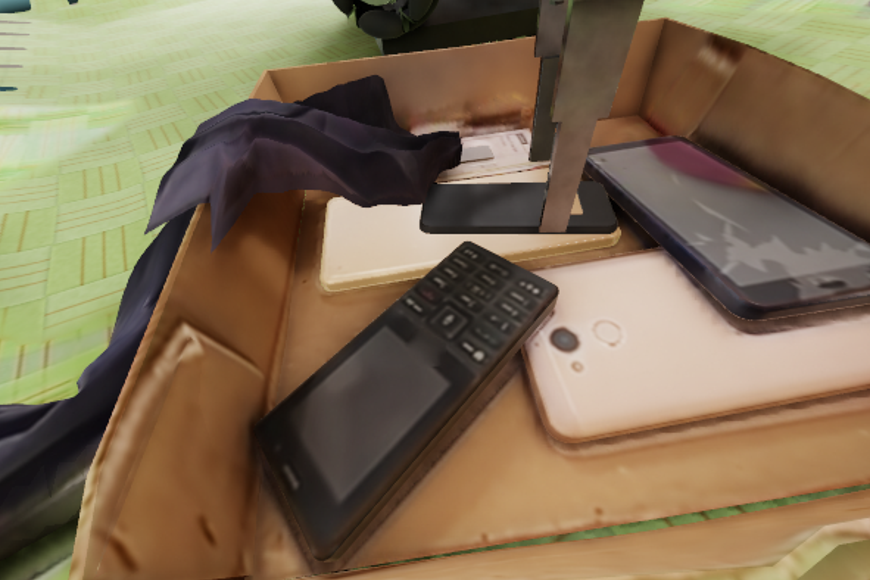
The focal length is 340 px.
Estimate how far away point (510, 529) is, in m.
0.116
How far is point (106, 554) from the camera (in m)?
0.072
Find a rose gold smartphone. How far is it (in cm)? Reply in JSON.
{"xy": [624, 334], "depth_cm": 14.7}
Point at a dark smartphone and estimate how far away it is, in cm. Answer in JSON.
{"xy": [738, 255], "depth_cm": 15.5}
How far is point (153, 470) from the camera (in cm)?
8.7
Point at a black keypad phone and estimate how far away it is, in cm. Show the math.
Pixel: (471, 299)
Opposite edges: (287, 503), (499, 256)
Size in pixels = sqrt((499 - 287)^2 + (503 - 256)^2) = 326 px
Actual size ≈ 13.3 cm
Depth = focal length * actual size / size in pixels = 340 * 13.3 / 326 = 13.9 cm
